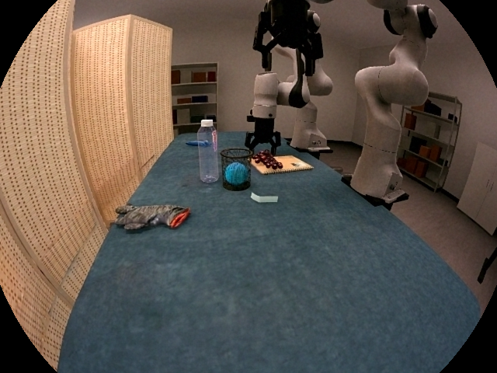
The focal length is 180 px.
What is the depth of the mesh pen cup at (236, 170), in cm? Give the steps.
Physical size: about 12.5 cm
Opposite edges: (236, 147), (236, 190)
Size in the image = 190 - 147 = 43 px
Depth = focal length * physical size / size in the image = 180 * 12.5 / 43 = 52.3 cm
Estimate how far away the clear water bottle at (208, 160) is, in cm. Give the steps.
Physical size: about 15.8 cm
Opposite edges: (207, 126), (209, 182)
Size in the image = sqrt((209 - 207)^2 + (182 - 126)^2) = 56 px
Depth = focal length * physical size / size in the image = 180 * 15.8 / 56 = 50.8 cm
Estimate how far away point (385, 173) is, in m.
0.416
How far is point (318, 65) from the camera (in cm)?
69.7
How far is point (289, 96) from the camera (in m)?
0.606
